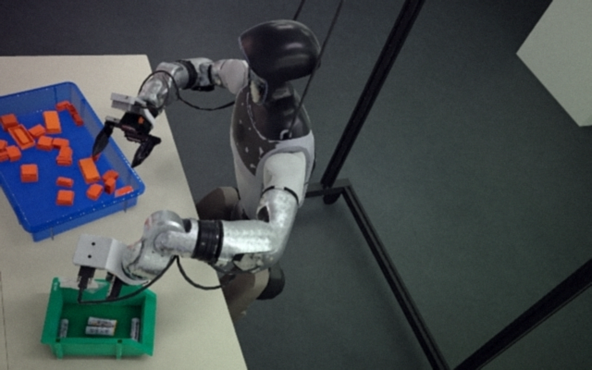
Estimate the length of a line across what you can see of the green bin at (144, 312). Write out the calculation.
Physical size: about 18.9 cm
Edge pixels: (45, 316), (155, 324)
Size in the image = sqrt((155 - 45)^2 + (324 - 316)^2) = 110 px
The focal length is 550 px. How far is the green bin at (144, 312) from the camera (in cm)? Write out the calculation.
Depth = focal length * physical size / size in the image = 550 * 18.9 / 110 = 94.5 cm
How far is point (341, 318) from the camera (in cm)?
207.0
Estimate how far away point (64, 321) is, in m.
0.991
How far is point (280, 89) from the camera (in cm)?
101.6
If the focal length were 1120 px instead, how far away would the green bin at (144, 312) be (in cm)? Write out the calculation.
Depth = focal length * physical size / size in the image = 1120 * 18.9 / 110 = 192.4 cm
